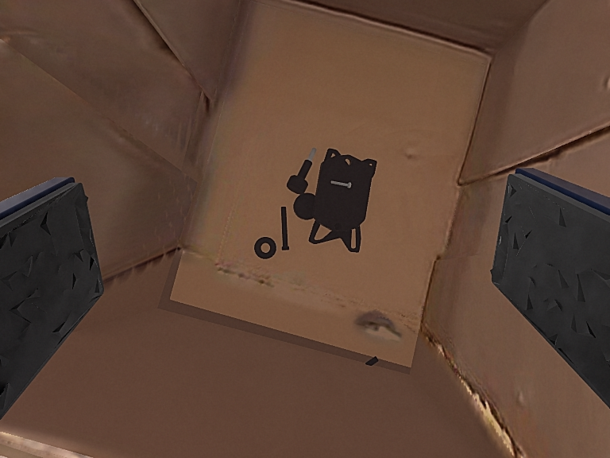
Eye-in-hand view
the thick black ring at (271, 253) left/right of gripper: Left.
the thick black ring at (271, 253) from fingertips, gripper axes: Left: 0.023m / down: 0.147m / forward: 0.317m.
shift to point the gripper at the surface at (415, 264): Right: 0.129m / down: 0.162m.
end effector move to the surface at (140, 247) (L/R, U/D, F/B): Left: 0.128m / down: 0.109m / forward: 0.248m.
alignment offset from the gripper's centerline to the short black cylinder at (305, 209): Right: 0.013m / down: 0.105m.
